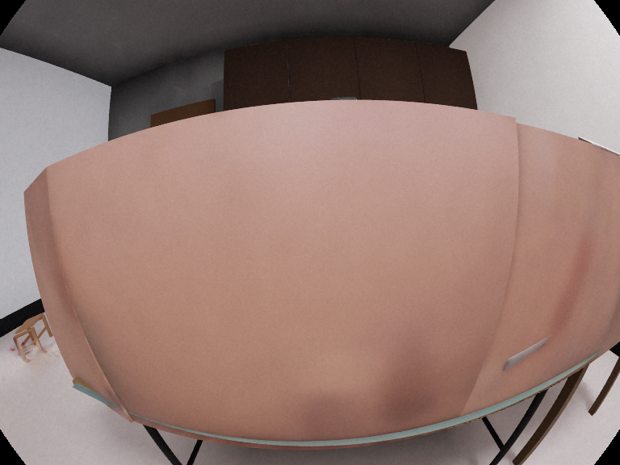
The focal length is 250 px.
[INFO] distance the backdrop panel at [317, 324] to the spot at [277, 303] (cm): 4.4
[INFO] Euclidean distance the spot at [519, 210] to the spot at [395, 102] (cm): 18.0
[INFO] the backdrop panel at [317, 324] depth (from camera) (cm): 23.5
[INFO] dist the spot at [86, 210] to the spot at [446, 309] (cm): 41.9
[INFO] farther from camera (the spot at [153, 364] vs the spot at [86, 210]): spot at [153, 364]
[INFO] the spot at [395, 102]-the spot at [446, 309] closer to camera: spot at [395, 102]
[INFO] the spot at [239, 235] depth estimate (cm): 21.7
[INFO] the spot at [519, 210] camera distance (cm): 21.0
